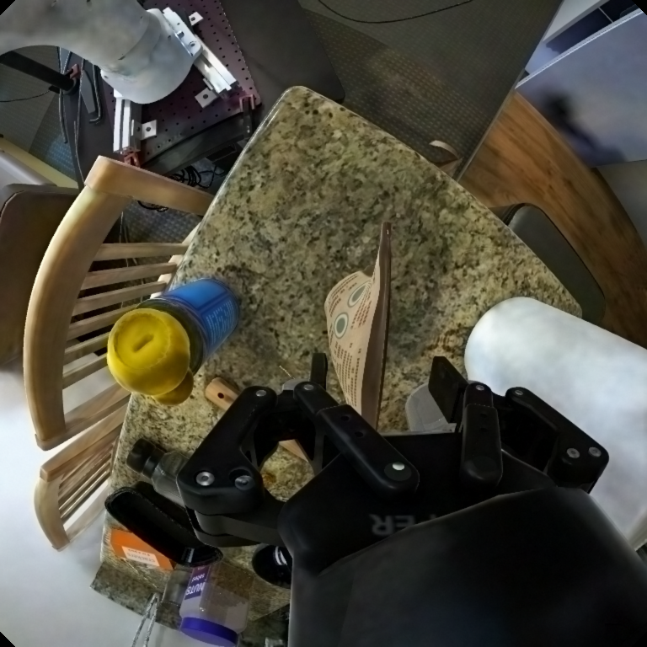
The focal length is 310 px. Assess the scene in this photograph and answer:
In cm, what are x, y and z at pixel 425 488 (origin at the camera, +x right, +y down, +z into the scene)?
(2.7, 4.4, 7.1)

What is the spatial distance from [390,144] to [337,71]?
117.9cm

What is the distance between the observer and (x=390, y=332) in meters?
0.341

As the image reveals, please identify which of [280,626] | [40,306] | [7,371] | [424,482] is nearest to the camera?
[424,482]

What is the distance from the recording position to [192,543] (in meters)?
0.462

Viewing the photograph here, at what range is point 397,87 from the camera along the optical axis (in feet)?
3.433

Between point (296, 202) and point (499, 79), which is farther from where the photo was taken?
point (499, 79)

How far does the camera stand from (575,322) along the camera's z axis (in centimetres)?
22.5

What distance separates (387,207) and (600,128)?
1.512 meters

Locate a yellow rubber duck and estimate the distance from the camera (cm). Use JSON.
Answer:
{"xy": [161, 342], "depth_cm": 18.4}

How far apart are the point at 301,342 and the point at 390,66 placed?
4.538ft

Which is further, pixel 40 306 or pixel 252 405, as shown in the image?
pixel 40 306

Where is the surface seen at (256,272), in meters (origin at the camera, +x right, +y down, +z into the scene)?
(-0.072, -0.055, 0.322)

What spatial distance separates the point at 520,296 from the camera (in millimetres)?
324

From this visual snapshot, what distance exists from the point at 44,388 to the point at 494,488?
20.57 inches

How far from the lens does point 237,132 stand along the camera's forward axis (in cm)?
47.1

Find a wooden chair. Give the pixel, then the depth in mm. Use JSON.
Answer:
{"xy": [47, 382], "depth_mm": 318}

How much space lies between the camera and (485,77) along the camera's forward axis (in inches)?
39.45

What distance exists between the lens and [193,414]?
374 millimetres

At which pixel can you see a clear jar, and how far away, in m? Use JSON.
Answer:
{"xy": [209, 585], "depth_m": 0.406}
